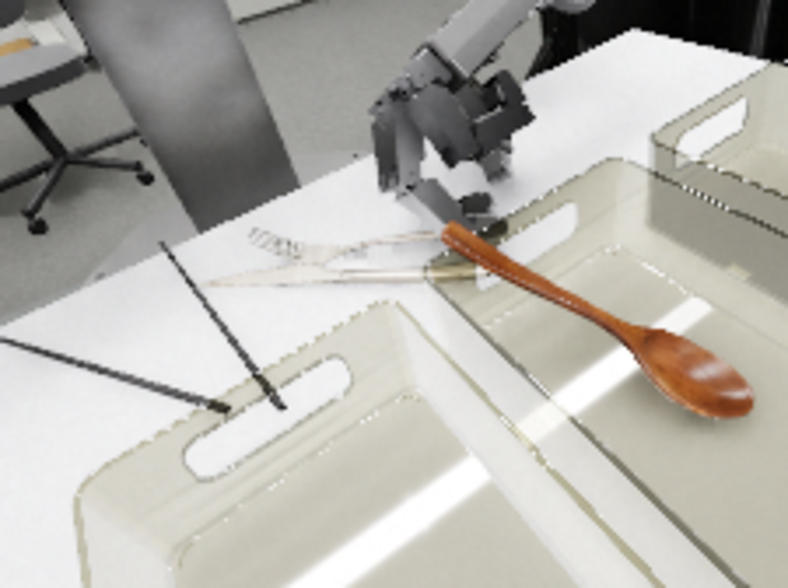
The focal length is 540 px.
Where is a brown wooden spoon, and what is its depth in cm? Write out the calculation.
Position in the image: (712, 379)
Edges: (441, 233), (749, 409)
Span in the image = sqrt((749 - 441)**2 + (409 - 233)**2) = 355 px
Real span ~ 18.3 cm
Distance = focal length * real span / span in the image = 540 * 18.3 / 355 = 27.8 cm
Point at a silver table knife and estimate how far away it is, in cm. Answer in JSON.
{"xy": [390, 278], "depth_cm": 39.0}
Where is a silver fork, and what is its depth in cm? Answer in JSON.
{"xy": [418, 236], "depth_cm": 42.3}
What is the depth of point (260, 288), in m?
0.413
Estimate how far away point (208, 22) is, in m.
0.570
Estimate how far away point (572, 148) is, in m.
0.501
